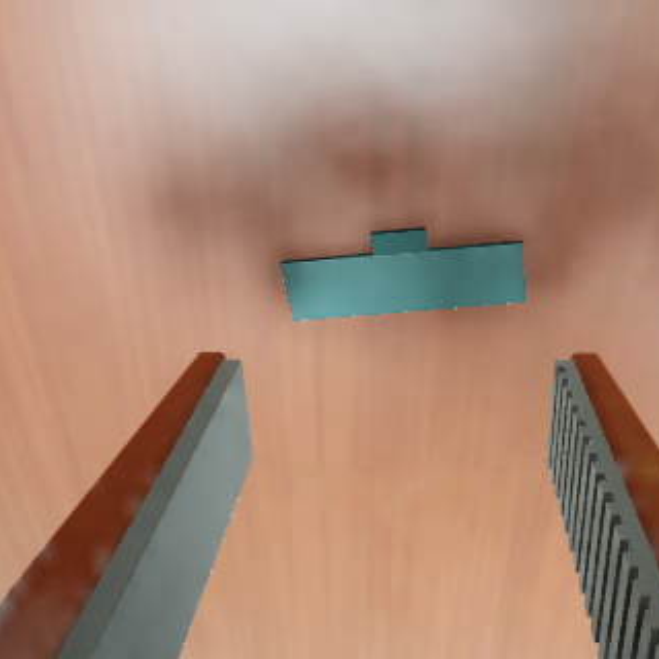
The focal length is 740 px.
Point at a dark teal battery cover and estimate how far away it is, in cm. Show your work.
Location: (316, 295)
Opposite edges: (284, 280), (522, 260)
Span in pixels = √((522 - 284)² + (280 - 260)²) = 239 px
Physical span ≈ 5.3 cm
Distance from the camera = focal length × physical span / span in pixels = 740 × 5.3 / 239 = 16.4 cm
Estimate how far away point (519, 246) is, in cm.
15.9
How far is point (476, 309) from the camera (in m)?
0.171
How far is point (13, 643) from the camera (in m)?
0.067
